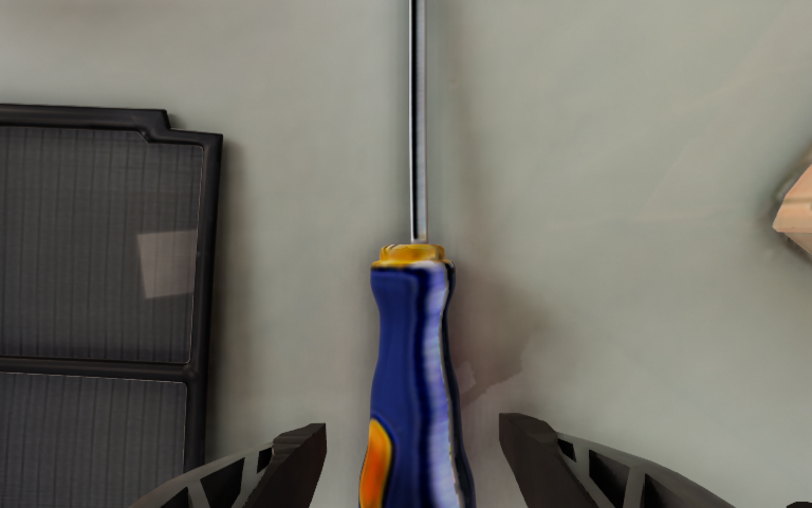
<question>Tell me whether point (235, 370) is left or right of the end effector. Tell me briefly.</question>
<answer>Left, judging by the image.</answer>
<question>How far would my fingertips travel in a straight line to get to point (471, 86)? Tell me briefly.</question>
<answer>roughly 9.9cm</answer>
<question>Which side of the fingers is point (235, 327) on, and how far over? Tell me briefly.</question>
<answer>Around 5.3cm left.</answer>
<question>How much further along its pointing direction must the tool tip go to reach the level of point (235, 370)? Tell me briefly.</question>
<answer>Estimated 1.9cm.</answer>
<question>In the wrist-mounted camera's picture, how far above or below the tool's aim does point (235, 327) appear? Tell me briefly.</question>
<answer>2.7cm up relative to the gripper axis.</answer>
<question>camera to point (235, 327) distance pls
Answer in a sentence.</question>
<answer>The camera is 13.2cm from point (235, 327).</answer>
